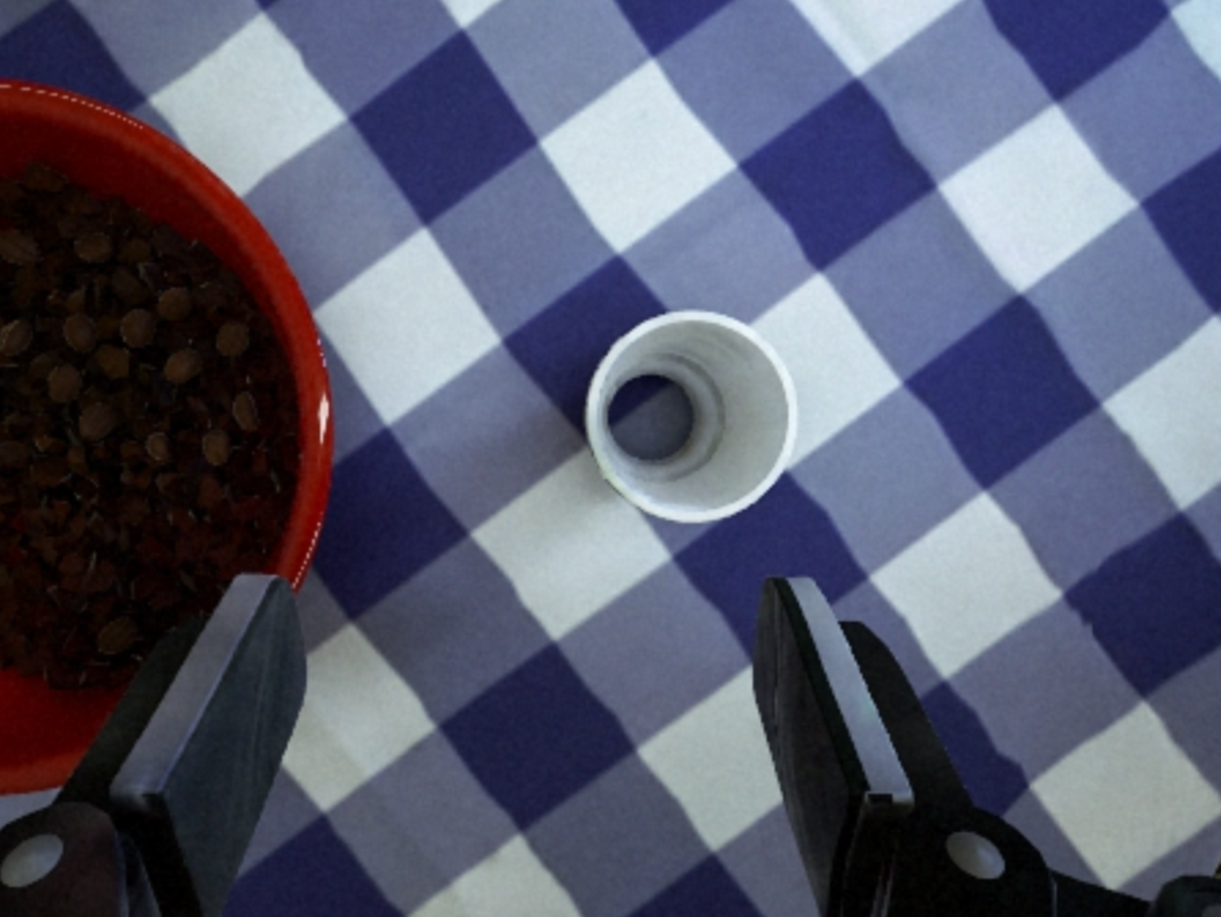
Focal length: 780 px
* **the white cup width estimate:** 4 centimetres
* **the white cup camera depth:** 18 centimetres
